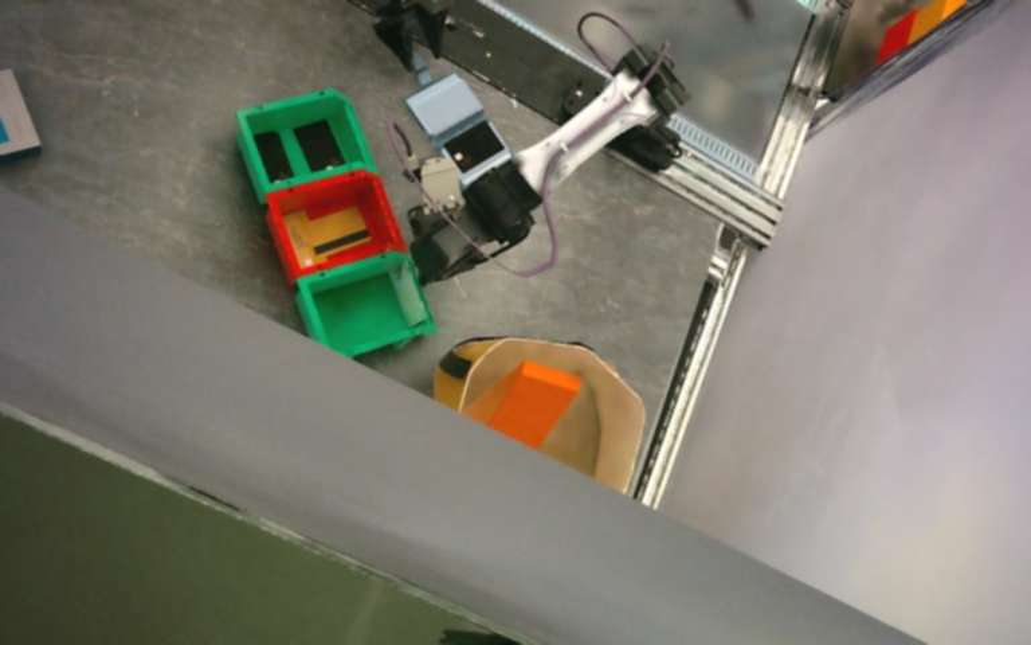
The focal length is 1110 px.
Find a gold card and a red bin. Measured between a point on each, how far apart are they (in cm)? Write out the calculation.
Gold card: at (332, 239), depth ~ 157.6 cm
Red bin: at (361, 180), depth ~ 155.1 cm
Offset across the image ~ 9.2 cm
Depth offset = 157.6 - 155.1 = 2.5 cm
Distance = sqrt(offset across the image**2 + depth offset**2) = sqrt(9.2**2 + 2.5**2) = 9.5 cm
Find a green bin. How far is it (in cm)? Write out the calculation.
Position in the image: (356, 304)
Opposite edges: (304, 326), (422, 291)
Size in pixels = sqrt((422 - 304)**2 + (326 - 291)**2) = 123 px
Physical size ~ 17.3 cm
Depth = focal length * physical size / size in pixels = 1110 * 17.3 / 123 = 156.1 cm
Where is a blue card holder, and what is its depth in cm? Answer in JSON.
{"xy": [449, 94], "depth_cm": 168.6}
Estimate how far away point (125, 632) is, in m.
2.07
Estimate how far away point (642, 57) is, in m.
1.32
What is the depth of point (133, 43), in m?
1.54
